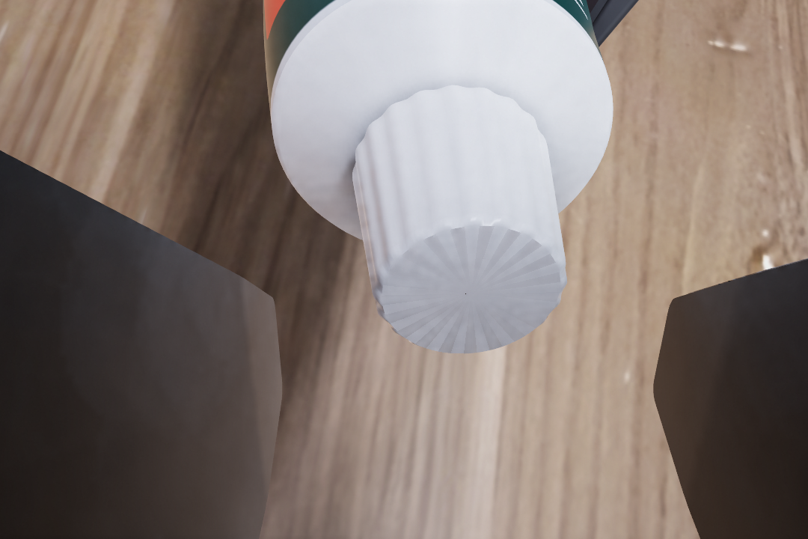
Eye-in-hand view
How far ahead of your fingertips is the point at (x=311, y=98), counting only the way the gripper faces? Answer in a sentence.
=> The fingertips would come level with the point at (x=311, y=98) after a forward move of 8 mm.
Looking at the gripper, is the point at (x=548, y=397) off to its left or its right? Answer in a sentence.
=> In this image, the point at (x=548, y=397) sits on the gripper's right.
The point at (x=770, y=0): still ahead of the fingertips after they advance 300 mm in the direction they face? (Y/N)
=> N
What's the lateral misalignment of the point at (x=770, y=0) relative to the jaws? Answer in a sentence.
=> The horizontal offset in the image from the tool tip to the point at (x=770, y=0) is 120 mm to the right.
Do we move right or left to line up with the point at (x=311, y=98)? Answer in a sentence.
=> To center on the point at (x=311, y=98), the arm must translate left.
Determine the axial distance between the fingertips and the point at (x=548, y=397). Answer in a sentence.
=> The approach depth from the fingertips to the point at (x=548, y=397) is about 106 mm.
